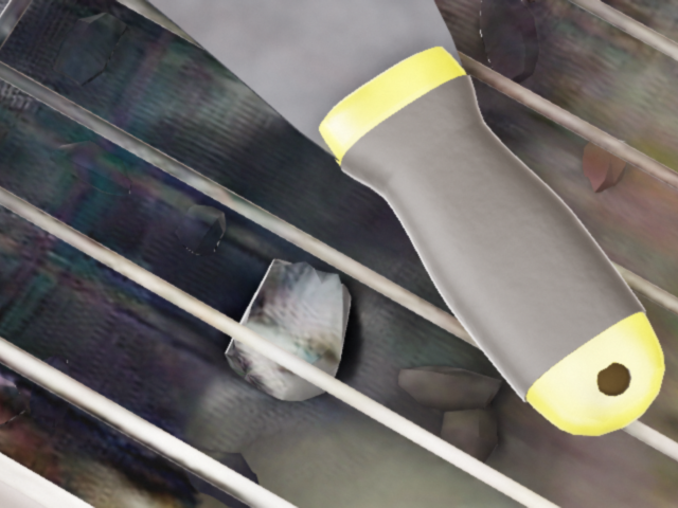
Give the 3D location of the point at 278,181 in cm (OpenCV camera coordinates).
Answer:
(-1.4, -1.6, 71.3)

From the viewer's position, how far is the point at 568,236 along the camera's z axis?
0.65 metres

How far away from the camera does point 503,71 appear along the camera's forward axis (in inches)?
28.55

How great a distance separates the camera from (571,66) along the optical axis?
72.8cm

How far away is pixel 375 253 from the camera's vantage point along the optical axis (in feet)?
2.32

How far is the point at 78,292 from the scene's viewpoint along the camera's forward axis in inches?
27.78

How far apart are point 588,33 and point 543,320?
112 mm

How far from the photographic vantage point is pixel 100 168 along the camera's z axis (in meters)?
0.71

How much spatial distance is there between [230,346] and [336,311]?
2.5 cm

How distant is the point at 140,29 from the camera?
724 millimetres

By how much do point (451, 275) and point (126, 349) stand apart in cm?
9.0

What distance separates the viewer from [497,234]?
646 mm

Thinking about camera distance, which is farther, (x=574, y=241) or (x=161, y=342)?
(x=161, y=342)

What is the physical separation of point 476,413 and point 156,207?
85mm

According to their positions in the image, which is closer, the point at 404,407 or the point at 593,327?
the point at 593,327

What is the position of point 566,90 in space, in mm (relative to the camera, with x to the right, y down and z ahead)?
(52, -37, 726)

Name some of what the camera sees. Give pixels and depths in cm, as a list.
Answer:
- metal scraper [515, 271]: 64.3 cm
- wire grill grate [226, 197]: 66.9 cm
